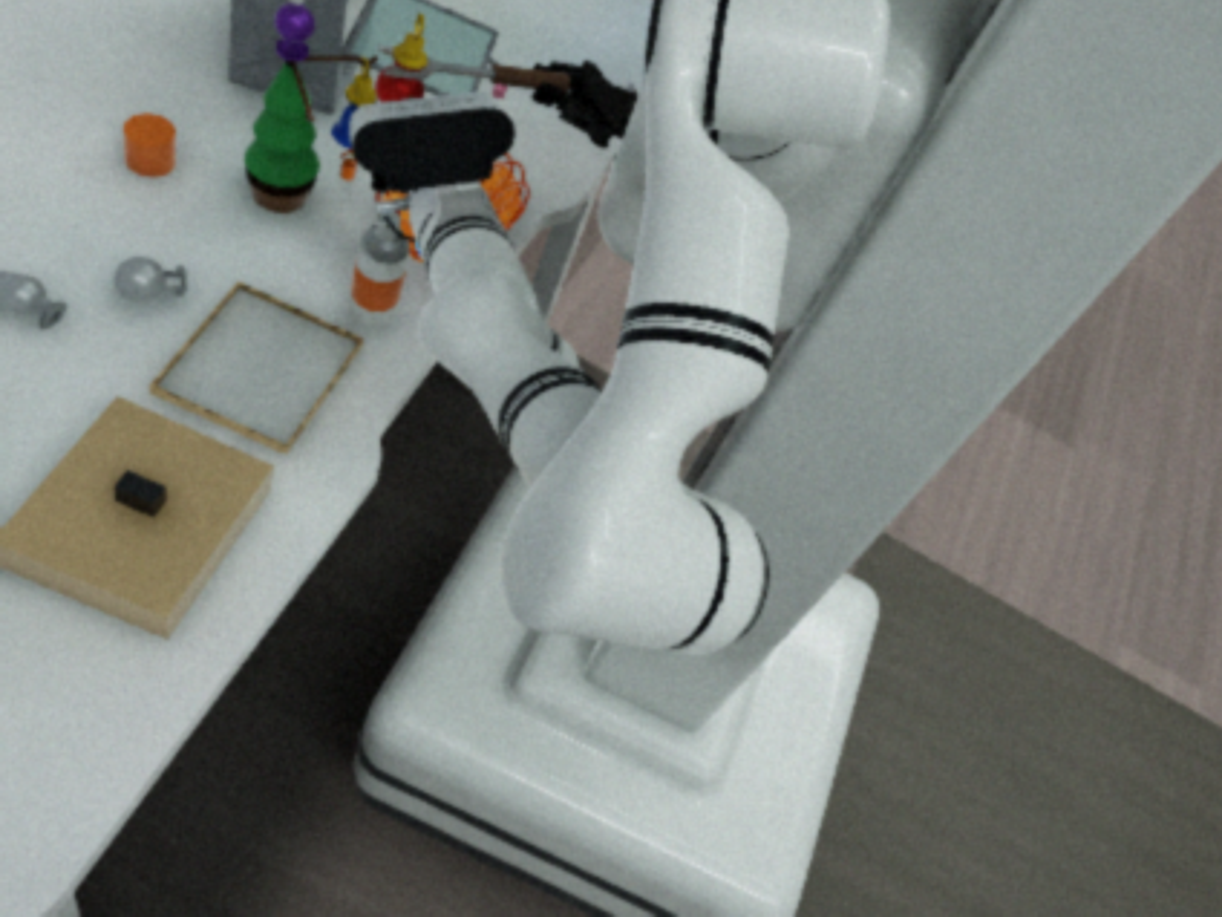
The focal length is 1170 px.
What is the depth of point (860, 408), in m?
0.91
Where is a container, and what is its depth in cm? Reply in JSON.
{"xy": [384, 255], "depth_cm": 99.5}
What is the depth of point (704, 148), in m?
0.54
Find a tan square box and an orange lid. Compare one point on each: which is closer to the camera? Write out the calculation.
Tan square box: at (185, 485), depth: about 88.0 cm
Orange lid: at (145, 136), depth: about 105.6 cm
Comparison: 88.0 < 105.6
Closer: tan square box
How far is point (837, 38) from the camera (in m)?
0.54
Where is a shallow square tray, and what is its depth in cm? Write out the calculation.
Position in the image: (283, 356)
Edge pixels: (190, 335), (325, 397)
Size in the image = sqrt((325 - 190)^2 + (397 - 335)^2) = 149 px
Actual size: about 12.3 cm
Depth = focal length * actual size / size in the image = 1170 * 12.3 / 149 = 96.6 cm
